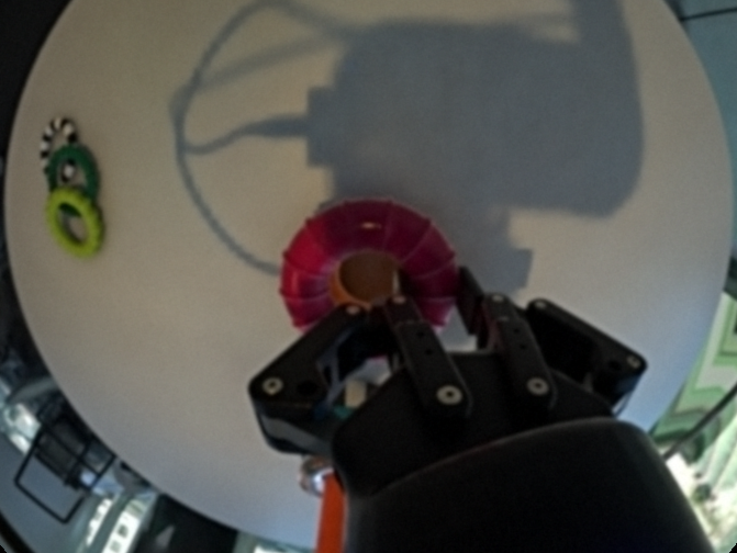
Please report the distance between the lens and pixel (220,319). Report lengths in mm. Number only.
226

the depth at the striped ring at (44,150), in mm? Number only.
159

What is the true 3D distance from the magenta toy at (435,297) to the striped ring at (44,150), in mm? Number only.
342

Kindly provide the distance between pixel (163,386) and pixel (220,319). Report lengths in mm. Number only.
129

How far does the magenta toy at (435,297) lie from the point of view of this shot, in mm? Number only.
154

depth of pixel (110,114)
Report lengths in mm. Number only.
159

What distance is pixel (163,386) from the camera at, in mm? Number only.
263

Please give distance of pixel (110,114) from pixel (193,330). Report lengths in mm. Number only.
187

